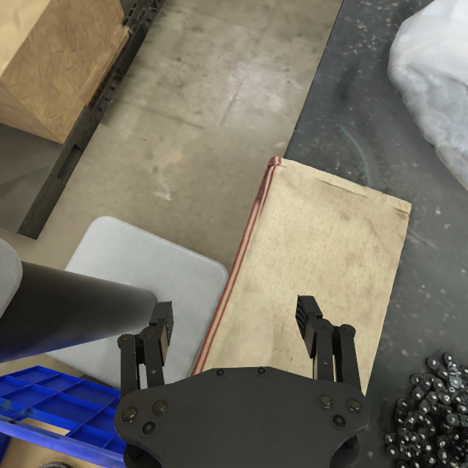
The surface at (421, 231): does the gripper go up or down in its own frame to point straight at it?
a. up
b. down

b

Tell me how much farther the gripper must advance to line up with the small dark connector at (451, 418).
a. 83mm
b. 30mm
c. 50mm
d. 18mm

d

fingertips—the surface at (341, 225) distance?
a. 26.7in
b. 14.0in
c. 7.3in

c

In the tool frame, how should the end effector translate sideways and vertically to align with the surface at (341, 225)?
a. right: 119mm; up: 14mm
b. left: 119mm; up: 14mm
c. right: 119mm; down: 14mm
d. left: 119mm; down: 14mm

c

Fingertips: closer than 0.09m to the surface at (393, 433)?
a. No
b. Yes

a

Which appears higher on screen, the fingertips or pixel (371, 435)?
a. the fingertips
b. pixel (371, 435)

a

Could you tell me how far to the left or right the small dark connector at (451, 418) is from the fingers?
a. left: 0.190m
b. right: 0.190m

b

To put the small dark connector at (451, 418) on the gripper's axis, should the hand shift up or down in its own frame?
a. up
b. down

b

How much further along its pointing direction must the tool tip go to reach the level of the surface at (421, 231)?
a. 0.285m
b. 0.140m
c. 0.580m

b

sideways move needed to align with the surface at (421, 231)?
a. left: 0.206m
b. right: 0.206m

b

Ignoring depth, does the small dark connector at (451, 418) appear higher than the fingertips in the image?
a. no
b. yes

a

